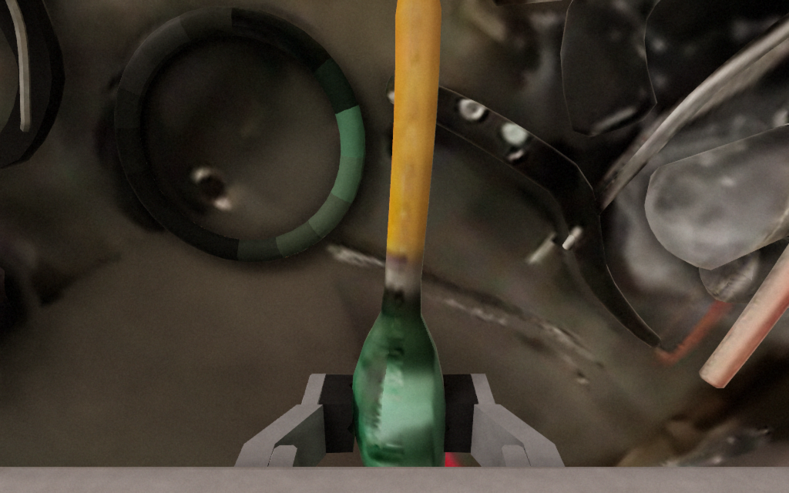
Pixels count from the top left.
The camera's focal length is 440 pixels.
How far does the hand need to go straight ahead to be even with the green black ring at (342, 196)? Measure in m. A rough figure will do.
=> 0.05
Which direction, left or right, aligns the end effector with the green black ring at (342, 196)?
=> left
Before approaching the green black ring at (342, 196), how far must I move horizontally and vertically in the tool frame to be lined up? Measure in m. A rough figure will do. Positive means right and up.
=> -0.02, 0.05
